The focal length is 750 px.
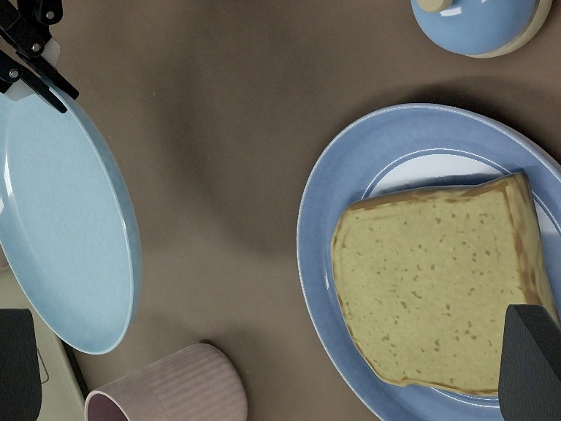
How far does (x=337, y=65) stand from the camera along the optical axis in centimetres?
43.7

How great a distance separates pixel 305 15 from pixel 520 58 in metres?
0.141

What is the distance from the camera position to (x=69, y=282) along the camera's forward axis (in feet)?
1.708

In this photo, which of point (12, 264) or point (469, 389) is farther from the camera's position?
point (12, 264)

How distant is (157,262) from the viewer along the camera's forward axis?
0.634m

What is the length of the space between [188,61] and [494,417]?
311mm

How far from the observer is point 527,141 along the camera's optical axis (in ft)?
1.108

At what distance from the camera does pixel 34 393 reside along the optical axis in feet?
0.452

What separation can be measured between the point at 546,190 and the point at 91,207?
26.6 centimetres

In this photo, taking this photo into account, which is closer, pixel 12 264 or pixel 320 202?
pixel 320 202

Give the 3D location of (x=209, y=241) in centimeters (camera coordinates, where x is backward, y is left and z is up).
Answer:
(-57.3, 5.4, -2.4)

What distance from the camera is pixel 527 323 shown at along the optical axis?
0.124 m

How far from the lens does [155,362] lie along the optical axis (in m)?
0.582

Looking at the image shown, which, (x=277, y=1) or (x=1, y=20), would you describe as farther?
(x=277, y=1)

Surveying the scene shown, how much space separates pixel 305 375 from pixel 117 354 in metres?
0.264

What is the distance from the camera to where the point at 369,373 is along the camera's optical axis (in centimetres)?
46.3

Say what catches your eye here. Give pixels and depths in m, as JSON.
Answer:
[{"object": "light blue plate", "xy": [65, 181], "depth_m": 0.481}, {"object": "bread", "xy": [418, 245], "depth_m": 0.393}]

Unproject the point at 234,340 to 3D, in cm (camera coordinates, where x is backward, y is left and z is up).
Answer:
(-58.2, 3.6, -10.0)
